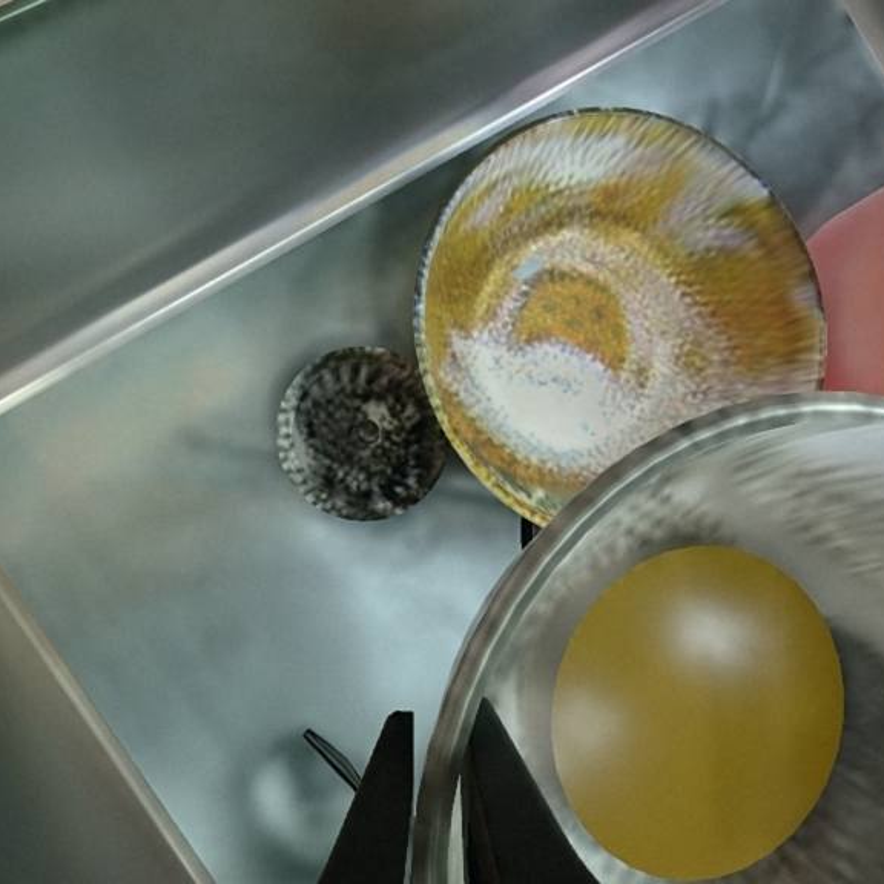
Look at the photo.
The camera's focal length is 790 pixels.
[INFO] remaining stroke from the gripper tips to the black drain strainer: 22 cm
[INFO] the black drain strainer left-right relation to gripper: left
